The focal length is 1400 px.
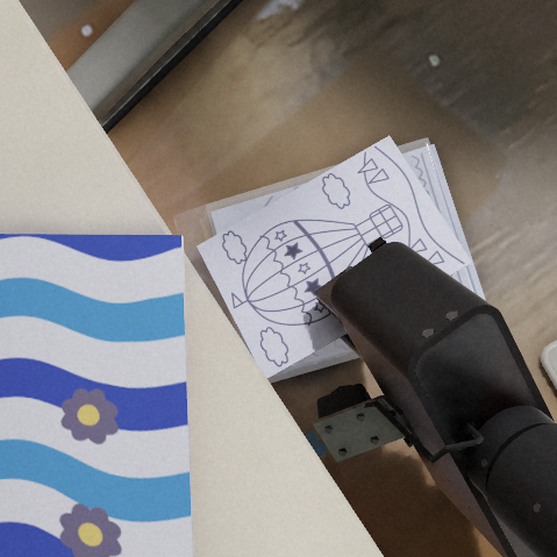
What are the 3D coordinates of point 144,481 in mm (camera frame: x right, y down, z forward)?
(-33, 50, 345)

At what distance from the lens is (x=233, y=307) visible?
0.735 m

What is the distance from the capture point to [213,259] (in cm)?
75.2

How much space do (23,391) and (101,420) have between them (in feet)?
0.071

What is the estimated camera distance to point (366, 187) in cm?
74.5

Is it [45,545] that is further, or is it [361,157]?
[361,157]

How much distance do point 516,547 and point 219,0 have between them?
0.345 metres

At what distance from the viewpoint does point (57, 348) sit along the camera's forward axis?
0.352m

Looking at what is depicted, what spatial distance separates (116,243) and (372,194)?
40.0cm

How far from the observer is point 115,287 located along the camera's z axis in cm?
35.3

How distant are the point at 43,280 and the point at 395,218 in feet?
1.302

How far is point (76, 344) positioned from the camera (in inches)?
13.85

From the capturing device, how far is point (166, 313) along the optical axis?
1.149 ft

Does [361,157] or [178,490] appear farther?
[361,157]

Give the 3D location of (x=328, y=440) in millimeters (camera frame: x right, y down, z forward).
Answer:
(23, 74, 643)

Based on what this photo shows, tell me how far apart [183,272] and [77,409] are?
43 millimetres

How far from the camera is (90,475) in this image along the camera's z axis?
0.347 m

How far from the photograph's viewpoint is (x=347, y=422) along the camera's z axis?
63.7 cm

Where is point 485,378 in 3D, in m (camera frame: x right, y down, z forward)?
(0.084, 0.040, 0.570)

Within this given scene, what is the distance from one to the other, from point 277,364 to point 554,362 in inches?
5.71
